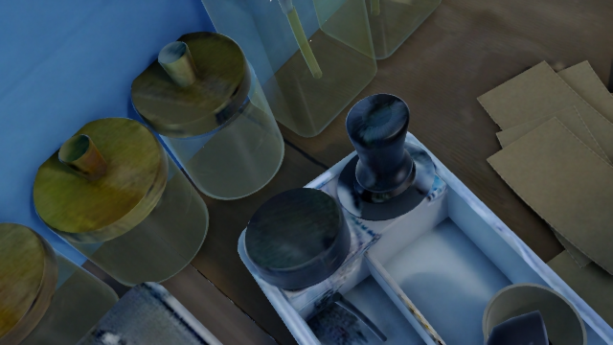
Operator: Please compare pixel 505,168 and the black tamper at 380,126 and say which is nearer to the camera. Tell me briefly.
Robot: It looks like the black tamper at 380,126 is nearer.
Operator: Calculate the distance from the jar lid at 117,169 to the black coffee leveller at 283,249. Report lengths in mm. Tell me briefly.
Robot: Roughly 126 mm.
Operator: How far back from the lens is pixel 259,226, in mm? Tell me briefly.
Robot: 386 mm, roughly.
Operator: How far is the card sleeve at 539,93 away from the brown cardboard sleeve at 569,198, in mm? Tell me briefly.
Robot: It's about 95 mm.
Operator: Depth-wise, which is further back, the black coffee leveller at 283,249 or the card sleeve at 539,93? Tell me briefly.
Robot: the card sleeve
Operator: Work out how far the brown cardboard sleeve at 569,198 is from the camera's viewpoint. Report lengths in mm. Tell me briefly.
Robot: Estimated at 433 mm.
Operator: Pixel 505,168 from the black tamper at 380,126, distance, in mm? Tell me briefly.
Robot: roughly 161 mm
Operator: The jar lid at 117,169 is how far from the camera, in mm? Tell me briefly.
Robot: Maybe 404 mm.
